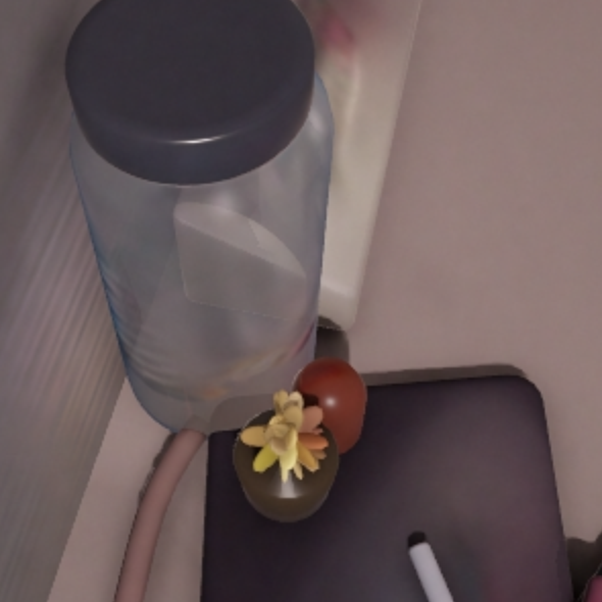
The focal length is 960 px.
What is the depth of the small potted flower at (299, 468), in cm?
33.8
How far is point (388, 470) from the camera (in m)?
0.362
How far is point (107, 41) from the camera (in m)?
0.258
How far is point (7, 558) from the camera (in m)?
0.311
